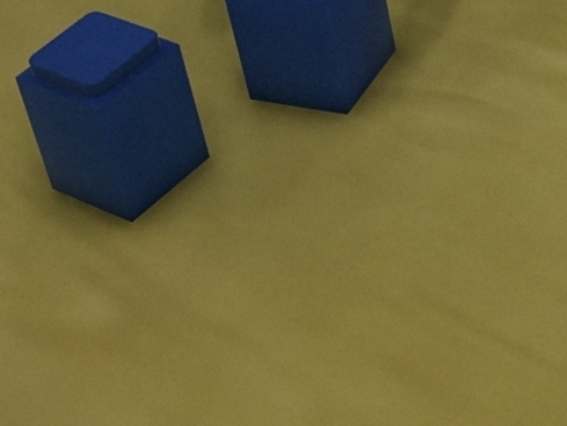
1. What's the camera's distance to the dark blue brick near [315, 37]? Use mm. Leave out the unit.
566
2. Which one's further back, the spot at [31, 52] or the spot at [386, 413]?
spot at [31, 52]
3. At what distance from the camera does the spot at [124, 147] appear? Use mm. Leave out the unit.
549
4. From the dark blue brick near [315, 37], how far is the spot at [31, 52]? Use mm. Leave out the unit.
111
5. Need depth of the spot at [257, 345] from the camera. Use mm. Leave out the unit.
512
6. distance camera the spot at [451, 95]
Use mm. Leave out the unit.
577
